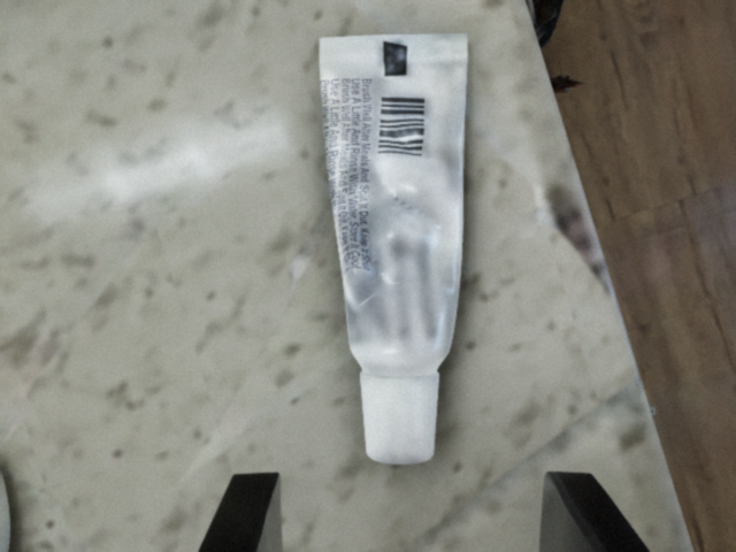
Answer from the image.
measured depth of the point at 704,534: 100 centimeters.
the white tube @ 369,135 camera distance: 14 centimeters.
depth to the point at 166,158: 15 centimeters.
